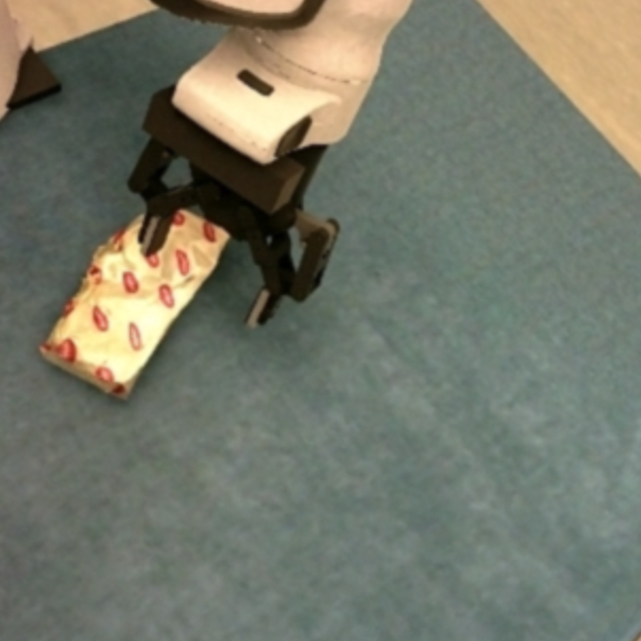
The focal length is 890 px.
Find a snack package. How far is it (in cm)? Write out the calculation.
Location: (164, 283)
Opposite edges: (77, 375), (187, 212)
Span in the image = √((187 - 77)² + (375 - 212)²) = 197 px
Actual span ≈ 15.4 cm
Depth = focal length · actual span / span in the image = 890 · 15.4 / 197 = 69.6 cm
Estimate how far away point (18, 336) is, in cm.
66.6
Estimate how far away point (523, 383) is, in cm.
76.6
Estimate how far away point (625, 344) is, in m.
0.81
